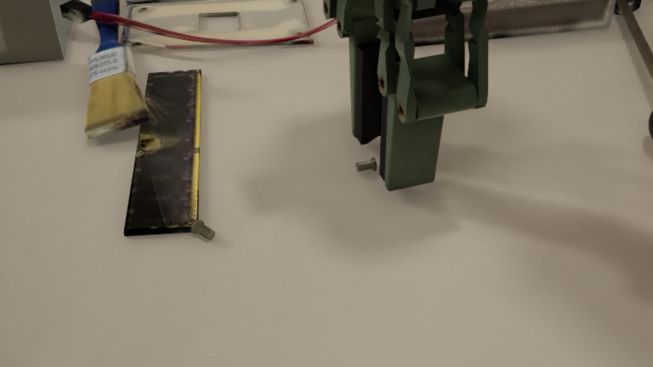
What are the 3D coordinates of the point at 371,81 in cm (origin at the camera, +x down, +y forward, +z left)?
(-4.6, 33.8, -2.0)

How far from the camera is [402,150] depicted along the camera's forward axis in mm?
315

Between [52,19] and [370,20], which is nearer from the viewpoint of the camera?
[370,20]

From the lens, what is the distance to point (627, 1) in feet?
1.537

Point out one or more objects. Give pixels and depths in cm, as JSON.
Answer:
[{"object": "red data cable", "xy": [71, 8], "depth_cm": 44.4}, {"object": "grey screw", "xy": [208, 233], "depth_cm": 31.0}, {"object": "dark memory stick", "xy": [169, 166], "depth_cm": 34.8}]

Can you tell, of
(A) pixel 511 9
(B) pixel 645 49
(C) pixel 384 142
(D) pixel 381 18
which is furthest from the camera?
(A) pixel 511 9

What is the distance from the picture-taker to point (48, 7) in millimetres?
416

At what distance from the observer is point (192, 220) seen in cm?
31.8

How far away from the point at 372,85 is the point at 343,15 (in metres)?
0.036

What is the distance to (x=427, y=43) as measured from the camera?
1.453ft

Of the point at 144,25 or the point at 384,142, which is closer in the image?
the point at 384,142

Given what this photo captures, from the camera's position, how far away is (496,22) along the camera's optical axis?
17.42 inches

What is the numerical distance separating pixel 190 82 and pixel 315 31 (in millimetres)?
83

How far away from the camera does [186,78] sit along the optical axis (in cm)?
41.2

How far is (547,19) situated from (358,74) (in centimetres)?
16.8

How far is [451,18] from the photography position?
0.942 feet

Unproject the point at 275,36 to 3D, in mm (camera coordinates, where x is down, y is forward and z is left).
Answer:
(-88, 449, 30)

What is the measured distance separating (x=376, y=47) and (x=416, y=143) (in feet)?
0.157
